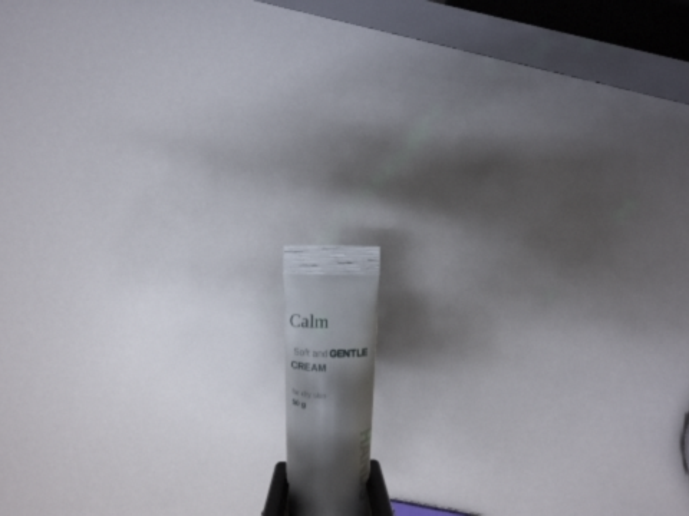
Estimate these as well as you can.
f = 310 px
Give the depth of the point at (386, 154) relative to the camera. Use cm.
20.4 cm
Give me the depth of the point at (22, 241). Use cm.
18.6 cm
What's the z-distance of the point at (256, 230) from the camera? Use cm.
19.6 cm
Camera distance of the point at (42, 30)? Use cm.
19.3 cm
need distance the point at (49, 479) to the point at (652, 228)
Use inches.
16.0 in
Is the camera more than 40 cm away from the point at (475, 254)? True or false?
false
